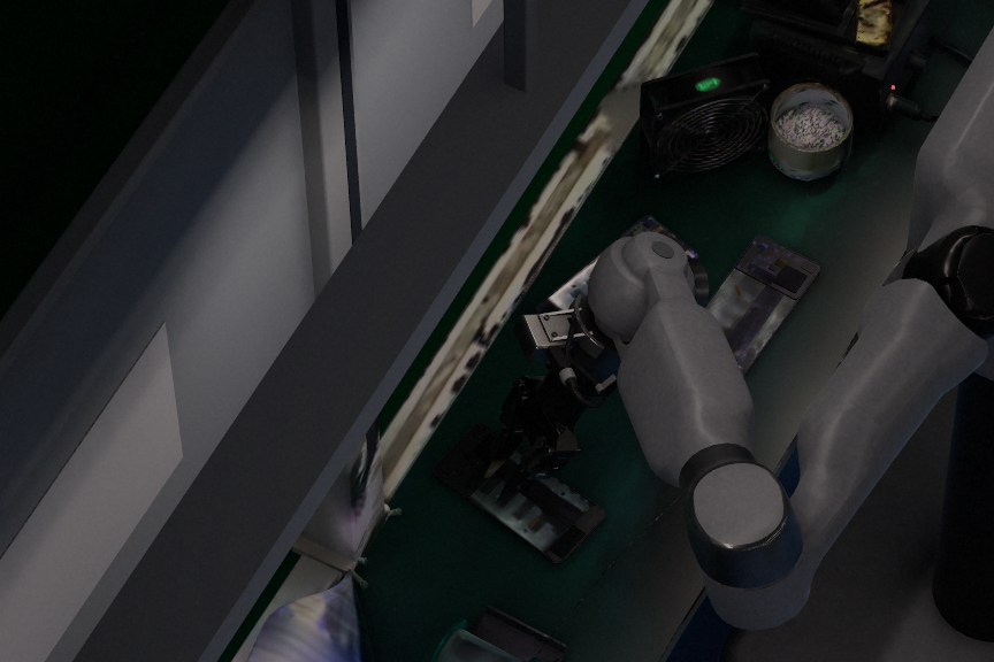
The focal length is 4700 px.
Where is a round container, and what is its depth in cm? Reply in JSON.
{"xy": [825, 131], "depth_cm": 467.8}
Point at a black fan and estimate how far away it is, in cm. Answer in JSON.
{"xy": [708, 122], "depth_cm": 463.1}
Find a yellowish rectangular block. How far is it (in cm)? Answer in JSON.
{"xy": [869, 33], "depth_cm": 465.3}
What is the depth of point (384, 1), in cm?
391.2
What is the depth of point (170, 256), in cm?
369.5
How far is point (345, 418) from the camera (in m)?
3.521
